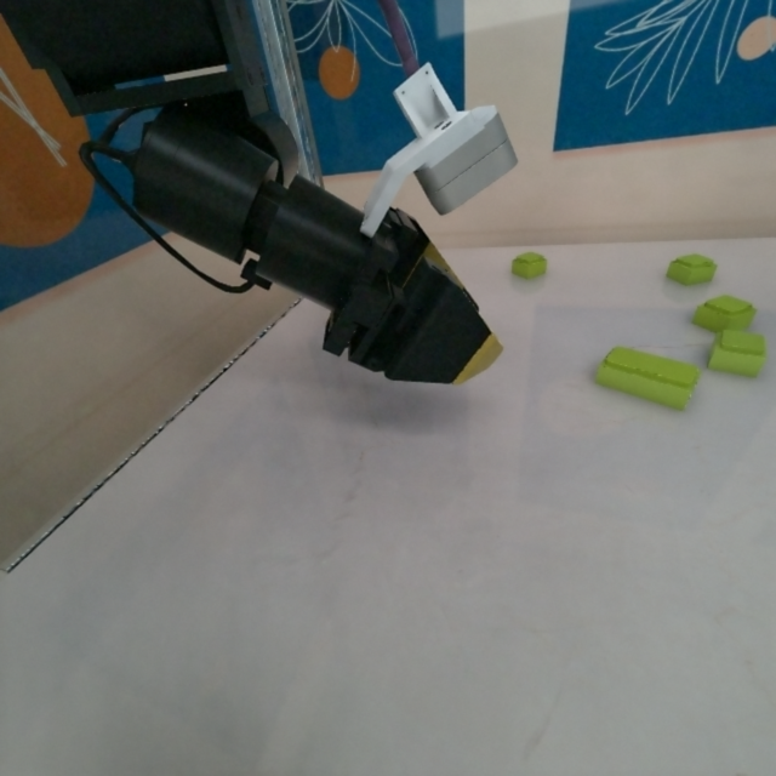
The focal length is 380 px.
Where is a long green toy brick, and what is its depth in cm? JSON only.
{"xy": [660, 378], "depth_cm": 29.1}
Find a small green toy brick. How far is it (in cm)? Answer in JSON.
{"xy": [741, 313], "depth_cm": 34.8}
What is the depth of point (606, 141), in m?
0.534
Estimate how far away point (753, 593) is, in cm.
18.9
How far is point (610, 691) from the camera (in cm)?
16.7
